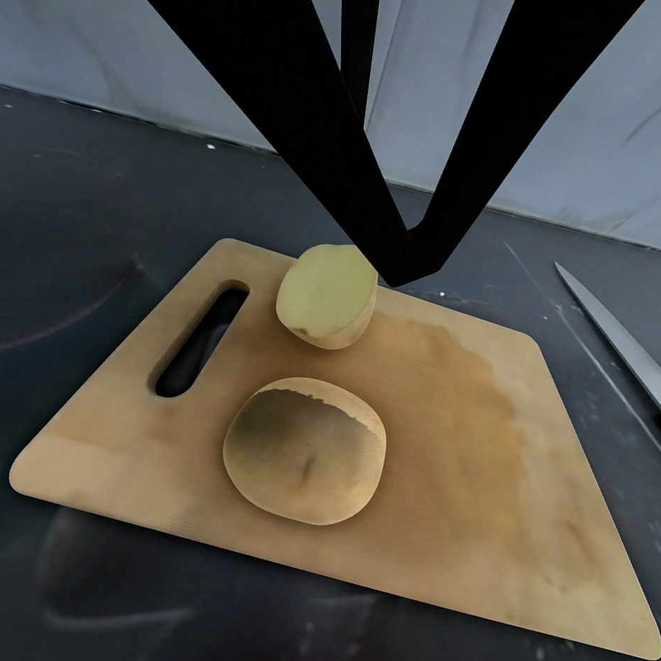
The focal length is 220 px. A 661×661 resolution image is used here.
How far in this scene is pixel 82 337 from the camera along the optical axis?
4.24 inches

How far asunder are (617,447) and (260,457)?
0.764 ft

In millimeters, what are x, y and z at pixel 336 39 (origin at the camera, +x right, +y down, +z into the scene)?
(4, -281, 217)

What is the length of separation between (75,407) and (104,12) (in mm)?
358

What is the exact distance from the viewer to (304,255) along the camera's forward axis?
5.26 inches

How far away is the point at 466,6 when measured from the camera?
0.207 meters

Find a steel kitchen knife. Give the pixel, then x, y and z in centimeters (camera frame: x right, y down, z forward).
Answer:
(619,339), at (27.3, 1.0, 21.5)

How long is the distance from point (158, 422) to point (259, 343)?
2.17 inches

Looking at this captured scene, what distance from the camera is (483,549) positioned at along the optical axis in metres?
0.090

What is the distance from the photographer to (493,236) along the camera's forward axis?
29.9cm

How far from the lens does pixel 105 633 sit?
62mm

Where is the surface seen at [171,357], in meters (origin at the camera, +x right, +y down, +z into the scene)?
(-0.085, 0.015, 0.110)

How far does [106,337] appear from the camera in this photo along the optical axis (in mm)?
111

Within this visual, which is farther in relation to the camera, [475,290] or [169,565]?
[475,290]

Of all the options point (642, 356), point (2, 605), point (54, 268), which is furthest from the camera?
point (642, 356)

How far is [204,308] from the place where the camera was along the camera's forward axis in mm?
128

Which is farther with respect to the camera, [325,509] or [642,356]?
[642,356]

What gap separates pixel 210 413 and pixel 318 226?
0.191 metres
